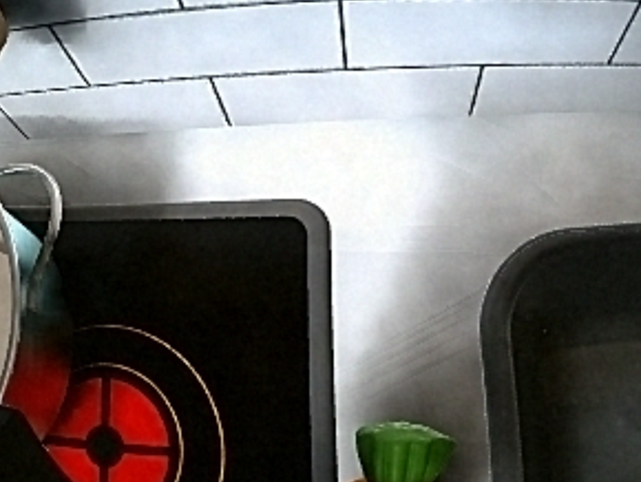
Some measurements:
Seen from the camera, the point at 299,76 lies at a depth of 20.7 cm.
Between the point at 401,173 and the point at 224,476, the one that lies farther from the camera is the point at 401,173.
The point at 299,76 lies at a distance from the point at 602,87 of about 11.9 cm.
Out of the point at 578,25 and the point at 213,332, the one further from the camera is the point at 213,332.
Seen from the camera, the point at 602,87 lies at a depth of 20.9 cm.
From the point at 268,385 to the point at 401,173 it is 9.4 cm.
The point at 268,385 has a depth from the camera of 20.2 cm.
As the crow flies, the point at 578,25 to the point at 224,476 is 19.4 cm.
